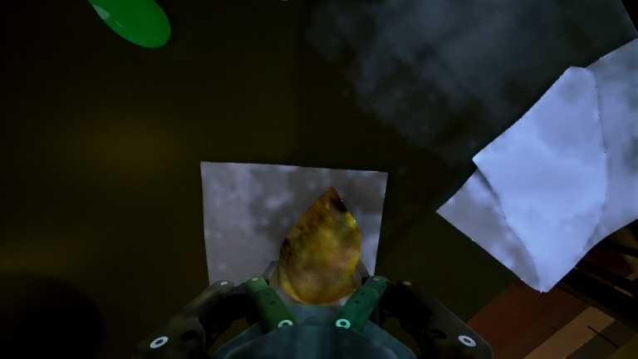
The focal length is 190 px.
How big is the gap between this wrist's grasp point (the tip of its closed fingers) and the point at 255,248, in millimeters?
61

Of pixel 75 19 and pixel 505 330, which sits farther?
pixel 505 330

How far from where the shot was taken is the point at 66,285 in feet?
0.599

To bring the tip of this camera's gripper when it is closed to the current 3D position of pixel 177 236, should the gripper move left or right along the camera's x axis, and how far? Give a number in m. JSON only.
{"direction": "left", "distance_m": 0.131}

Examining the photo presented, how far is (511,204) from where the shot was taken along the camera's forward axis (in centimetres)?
18.7

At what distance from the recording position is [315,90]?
16.1 centimetres

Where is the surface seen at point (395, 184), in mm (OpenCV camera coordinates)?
(74, 4, 185)

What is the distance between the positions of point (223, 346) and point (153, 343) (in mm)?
27

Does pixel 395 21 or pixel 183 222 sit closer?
pixel 395 21

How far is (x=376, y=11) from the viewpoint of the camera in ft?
0.497

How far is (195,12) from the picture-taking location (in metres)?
0.143

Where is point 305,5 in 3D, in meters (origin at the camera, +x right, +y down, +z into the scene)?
(-0.011, -0.134, 0.147)

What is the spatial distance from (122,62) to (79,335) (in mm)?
269

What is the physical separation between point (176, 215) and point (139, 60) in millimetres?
128

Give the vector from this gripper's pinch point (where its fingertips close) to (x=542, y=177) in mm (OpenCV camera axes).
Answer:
(220, -86, 5)

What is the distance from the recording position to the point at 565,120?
0.582ft

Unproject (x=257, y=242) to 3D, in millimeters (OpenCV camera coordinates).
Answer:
(-59, 60, 183)

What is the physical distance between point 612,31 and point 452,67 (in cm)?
14.7

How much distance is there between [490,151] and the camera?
0.177 m

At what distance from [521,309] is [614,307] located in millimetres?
1207

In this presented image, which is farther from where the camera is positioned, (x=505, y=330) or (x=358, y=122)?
(x=505, y=330)

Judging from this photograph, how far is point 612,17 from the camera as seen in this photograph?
0.166m

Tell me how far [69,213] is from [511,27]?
413 millimetres

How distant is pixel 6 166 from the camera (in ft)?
0.513

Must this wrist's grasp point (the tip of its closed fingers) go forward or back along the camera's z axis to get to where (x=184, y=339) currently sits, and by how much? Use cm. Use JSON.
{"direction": "back", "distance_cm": 10.0}
